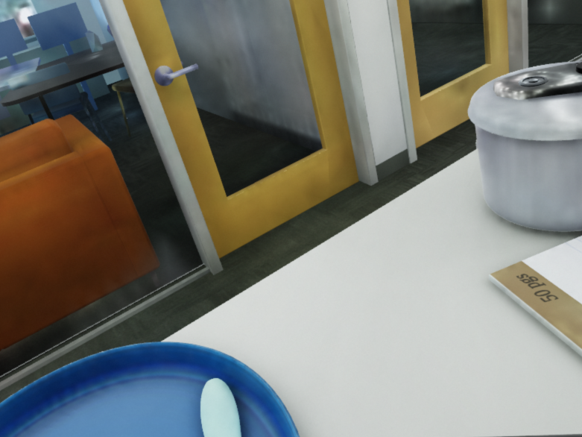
Estimate the true distance between the utensil at pixel column 220, row 431 and the surface at column 282, row 338.
Options: 13 centimeters | 9 centimeters
=> 9 centimeters
Estimate the distance between the camera and the surface at column 141, row 86.
Options: 865 centimeters | 187 centimeters | 403 centimeters
=> 187 centimeters
For this image, determine the depth of the utensil at pixel column 220, row 431.
Options: 63 centimeters | 29 centimeters
=> 29 centimeters
Which one is more in the foreground, the surface at column 27, row 422 or the surface at column 538, row 419?
Options: the surface at column 538, row 419 | the surface at column 27, row 422
=> the surface at column 538, row 419
How far off is the surface at column 282, row 338 from whoever took this picture?
Options: 36 centimeters | 56 centimeters
=> 36 centimeters
Which of these two is further from the camera: the surface at column 450, row 177, the surface at column 556, row 391?
Options: the surface at column 450, row 177 | the surface at column 556, row 391
=> the surface at column 450, row 177
Camera-to-surface at column 553, row 267 range?
Options: 17 centimeters | 73 centimeters | 152 centimeters | 35 centimeters
=> 35 centimeters
